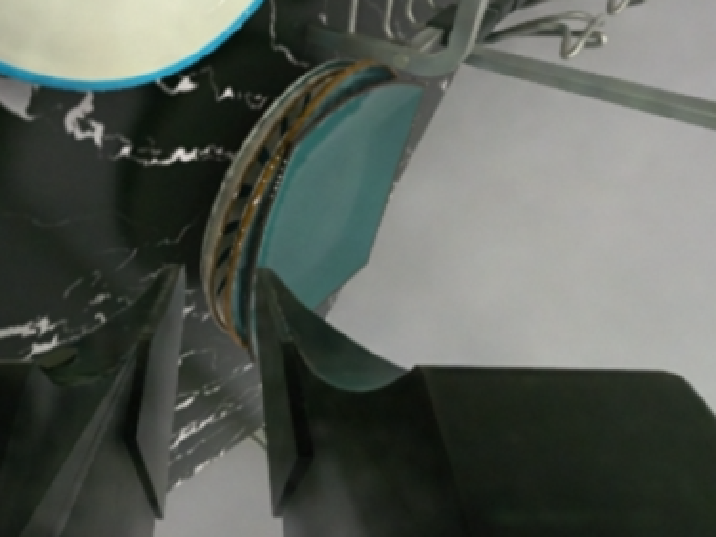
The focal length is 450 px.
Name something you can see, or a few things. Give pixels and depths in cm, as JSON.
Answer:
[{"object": "teal plate", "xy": [333, 222], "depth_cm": 36.2}]

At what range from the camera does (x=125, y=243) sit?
0.725 ft

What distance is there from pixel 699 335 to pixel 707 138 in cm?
18.4

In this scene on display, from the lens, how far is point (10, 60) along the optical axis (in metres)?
0.10

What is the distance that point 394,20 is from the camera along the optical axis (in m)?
0.37

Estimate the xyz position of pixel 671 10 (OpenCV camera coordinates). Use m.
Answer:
(0.274, -0.250, 0.524)

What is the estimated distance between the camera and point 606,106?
1.792ft

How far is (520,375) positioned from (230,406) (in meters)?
0.52

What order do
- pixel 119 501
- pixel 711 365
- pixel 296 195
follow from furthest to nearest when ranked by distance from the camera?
pixel 711 365
pixel 296 195
pixel 119 501

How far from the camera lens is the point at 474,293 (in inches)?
23.73

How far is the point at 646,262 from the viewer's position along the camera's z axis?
553 millimetres

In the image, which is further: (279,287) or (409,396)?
(279,287)

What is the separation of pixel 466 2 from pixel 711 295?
1.430ft

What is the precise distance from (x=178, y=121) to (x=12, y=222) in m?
0.10

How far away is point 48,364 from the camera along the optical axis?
2.30 inches

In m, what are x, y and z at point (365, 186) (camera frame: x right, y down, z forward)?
(-0.004, -0.068, 0.380)

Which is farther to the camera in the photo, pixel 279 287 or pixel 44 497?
pixel 279 287

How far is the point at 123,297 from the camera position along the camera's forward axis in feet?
0.80
